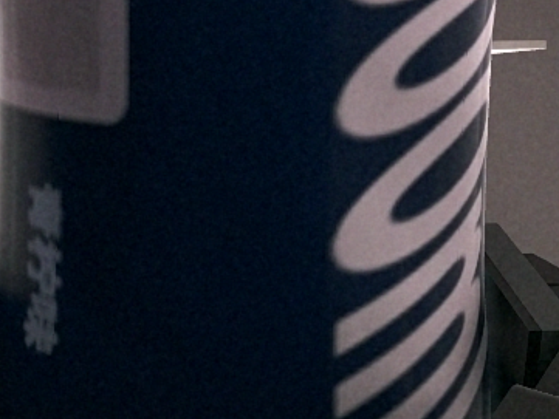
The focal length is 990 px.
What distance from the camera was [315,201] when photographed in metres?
0.11

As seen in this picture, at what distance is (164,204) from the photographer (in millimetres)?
105

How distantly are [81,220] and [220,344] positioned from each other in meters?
0.02

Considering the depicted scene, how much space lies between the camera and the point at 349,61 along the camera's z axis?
0.10m

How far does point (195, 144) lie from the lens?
10.3 centimetres

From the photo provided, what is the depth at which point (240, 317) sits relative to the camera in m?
0.11

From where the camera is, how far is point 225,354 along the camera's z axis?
0.11 metres

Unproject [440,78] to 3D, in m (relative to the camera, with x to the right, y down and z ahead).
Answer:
(0.018, -0.015, 0.111)

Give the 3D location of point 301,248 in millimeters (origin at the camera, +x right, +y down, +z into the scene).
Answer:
(2, 4, 106)

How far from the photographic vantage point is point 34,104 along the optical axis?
111 millimetres

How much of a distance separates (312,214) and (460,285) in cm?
2.5

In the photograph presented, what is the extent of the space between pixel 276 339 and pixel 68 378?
25 millimetres

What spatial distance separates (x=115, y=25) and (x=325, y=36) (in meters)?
0.02

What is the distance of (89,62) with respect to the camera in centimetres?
10.5

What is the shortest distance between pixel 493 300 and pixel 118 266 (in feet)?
0.17

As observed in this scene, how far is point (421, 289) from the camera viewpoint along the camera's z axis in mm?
115

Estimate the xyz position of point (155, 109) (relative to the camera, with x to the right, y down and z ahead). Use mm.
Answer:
(-13, -11, 103)
